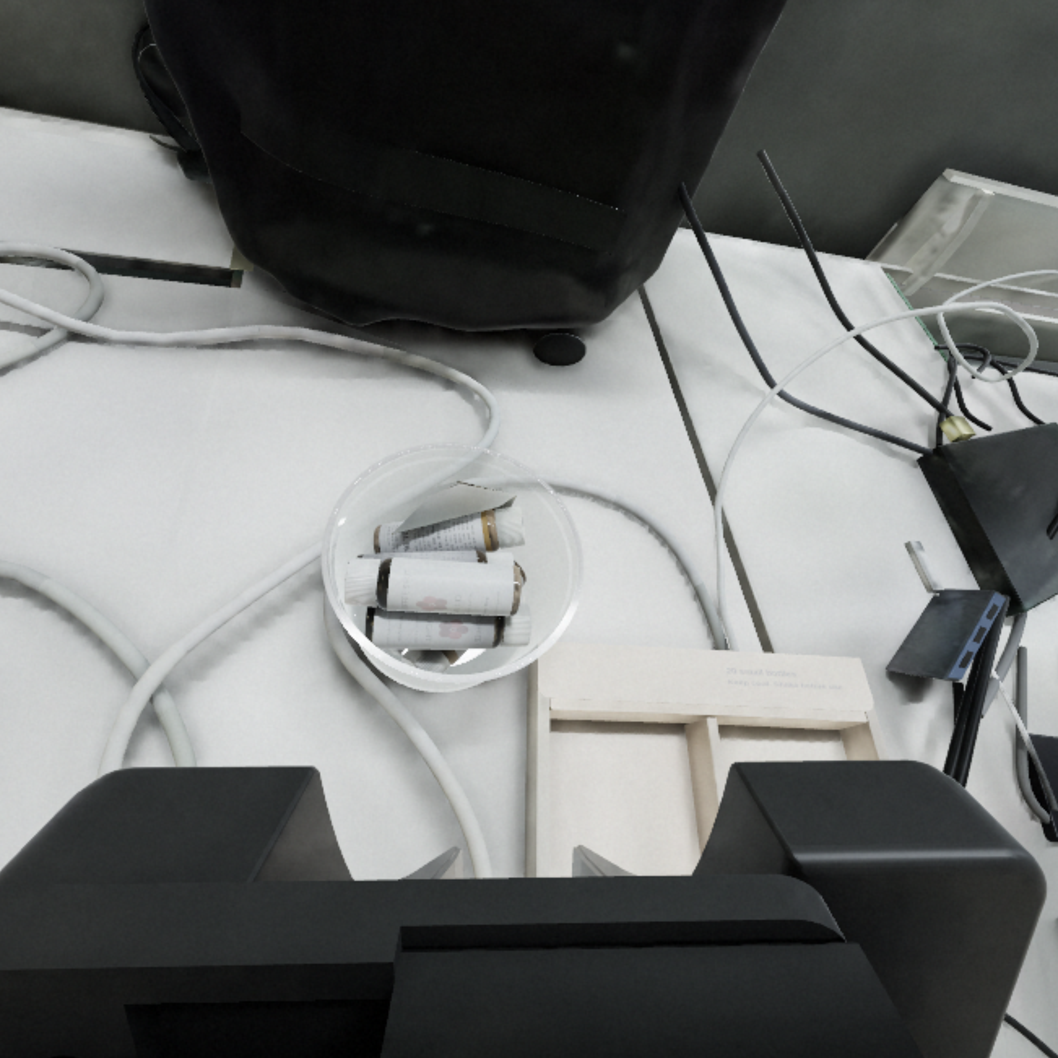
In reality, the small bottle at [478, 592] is 2.3 centimetres wide.
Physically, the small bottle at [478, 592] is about 6.4 centimetres in length.
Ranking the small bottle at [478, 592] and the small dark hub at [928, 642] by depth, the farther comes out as the small dark hub.
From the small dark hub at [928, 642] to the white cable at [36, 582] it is 50.7 centimetres.
